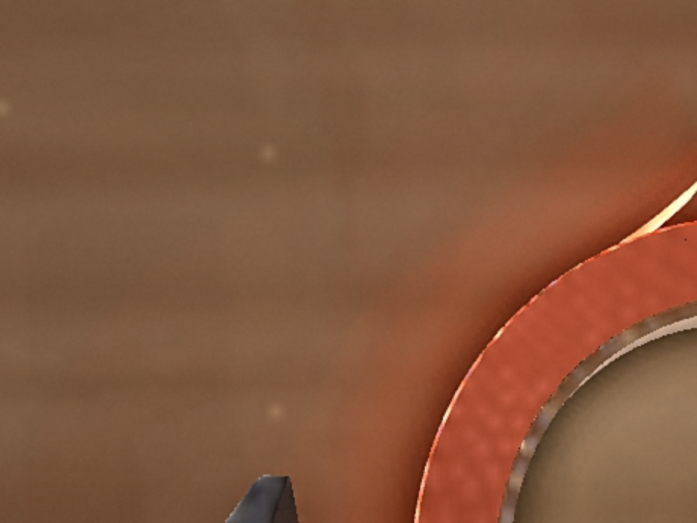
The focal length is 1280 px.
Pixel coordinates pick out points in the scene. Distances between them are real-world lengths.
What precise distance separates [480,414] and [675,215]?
0.049 meters

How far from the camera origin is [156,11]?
8.51 inches

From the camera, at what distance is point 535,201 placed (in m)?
0.203

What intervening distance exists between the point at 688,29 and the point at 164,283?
94 millimetres

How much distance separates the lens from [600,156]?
204 mm

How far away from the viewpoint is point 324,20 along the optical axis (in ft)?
0.699

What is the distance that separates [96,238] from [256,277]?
2.6 cm

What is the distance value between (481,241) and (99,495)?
7.1cm

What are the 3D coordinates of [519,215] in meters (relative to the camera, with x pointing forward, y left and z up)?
(0.203, -0.027, 0.007)

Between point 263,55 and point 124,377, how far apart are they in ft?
0.185

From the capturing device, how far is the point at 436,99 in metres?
0.208

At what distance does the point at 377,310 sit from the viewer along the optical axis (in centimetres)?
20.3

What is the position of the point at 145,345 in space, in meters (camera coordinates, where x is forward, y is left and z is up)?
(0.206, 0.031, -0.013)

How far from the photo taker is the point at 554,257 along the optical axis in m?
0.201

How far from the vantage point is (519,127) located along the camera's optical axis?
0.676 feet

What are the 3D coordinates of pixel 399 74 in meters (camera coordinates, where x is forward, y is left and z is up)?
(0.210, -0.008, 0.030)

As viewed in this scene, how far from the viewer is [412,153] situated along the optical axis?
0.207 m
